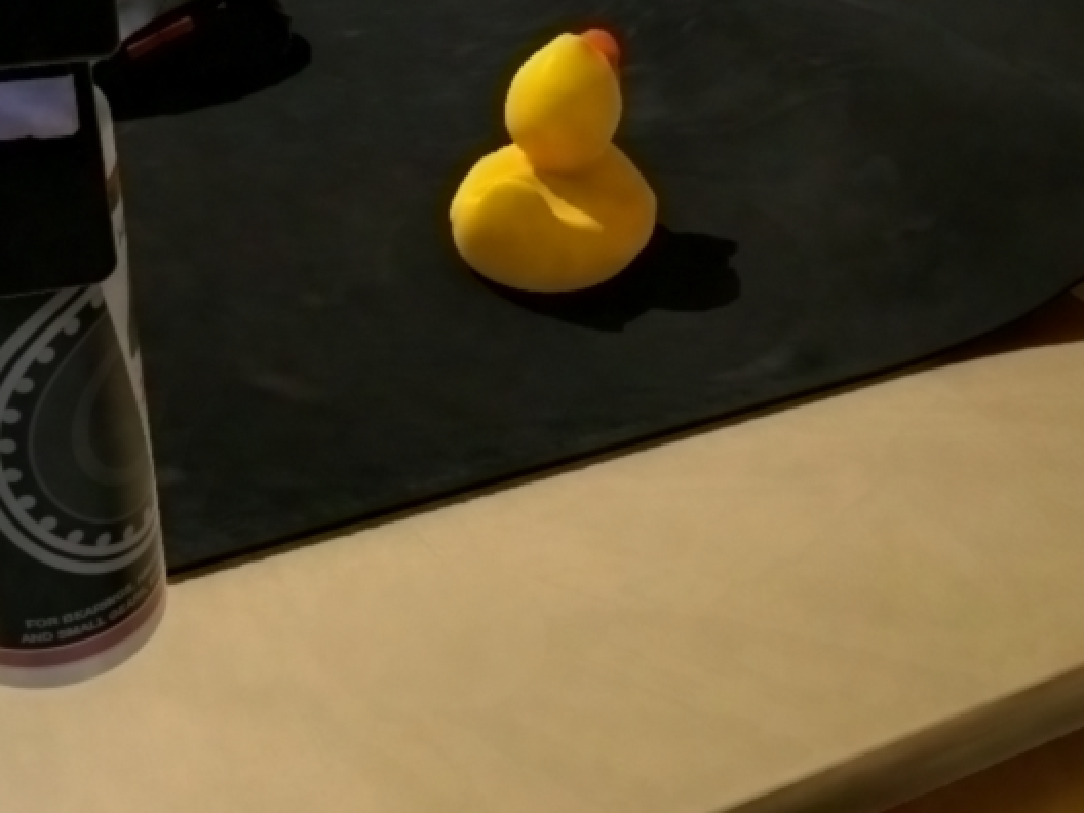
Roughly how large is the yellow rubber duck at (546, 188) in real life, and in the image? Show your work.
True size: about 6.7 cm
Opposite edges: (518, 71), (571, 289)
Size in pixels = sqrt((571 - 518)^2 + (289 - 71)^2) = 224 px
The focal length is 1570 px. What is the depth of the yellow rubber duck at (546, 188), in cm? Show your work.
Depth = focal length * true size / size in pixels = 1570 * 6.7 / 224 = 47.0 cm
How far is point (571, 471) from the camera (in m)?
0.42
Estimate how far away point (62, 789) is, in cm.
33.2
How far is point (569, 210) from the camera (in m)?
0.47
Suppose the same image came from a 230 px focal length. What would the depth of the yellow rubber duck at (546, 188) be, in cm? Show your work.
Depth = focal length * true size / size in pixels = 230 * 6.7 / 224 = 6.9 cm
